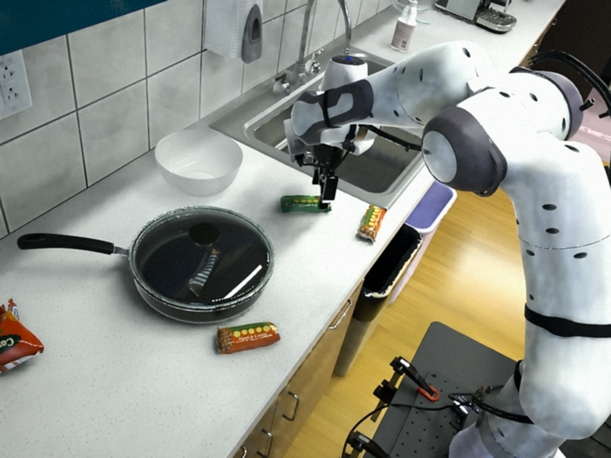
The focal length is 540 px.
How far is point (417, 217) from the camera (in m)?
2.329
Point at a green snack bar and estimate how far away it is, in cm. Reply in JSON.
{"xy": [302, 204], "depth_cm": 128.0}
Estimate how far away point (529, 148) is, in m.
0.643
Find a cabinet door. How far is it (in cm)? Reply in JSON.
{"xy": [312, 386], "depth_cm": 149.2}
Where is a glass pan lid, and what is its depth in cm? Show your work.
Pixel: (235, 250)
Edge pixels: (128, 257), (274, 257)
Size in the image = 274 - 128 = 146 px
Real size ~ 27.5 cm
Depth = focal length * real size / size in the image = 540 * 27.5 / 146 = 101.7 cm
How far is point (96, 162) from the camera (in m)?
1.223
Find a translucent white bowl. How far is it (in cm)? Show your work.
Pixel: (182, 158)
Edge pixels: (155, 156), (239, 170)
Size in the image = sqrt((239 - 155)**2 + (170 - 156)**2) = 85 px
Real size ~ 20.4 cm
Depth = focal length * real size / size in the image = 540 * 20.4 / 85 = 129.6 cm
